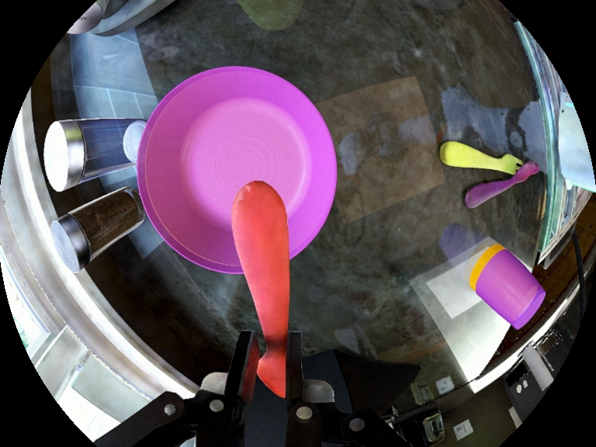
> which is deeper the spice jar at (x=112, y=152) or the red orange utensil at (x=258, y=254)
spice jar
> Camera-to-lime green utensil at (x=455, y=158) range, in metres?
0.142
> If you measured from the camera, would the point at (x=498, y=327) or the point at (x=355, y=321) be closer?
point at (x=355, y=321)
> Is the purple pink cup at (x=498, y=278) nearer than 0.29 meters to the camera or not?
Yep.
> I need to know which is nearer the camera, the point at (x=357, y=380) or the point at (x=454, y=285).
point at (x=454, y=285)
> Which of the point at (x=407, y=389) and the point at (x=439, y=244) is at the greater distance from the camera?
point at (x=407, y=389)
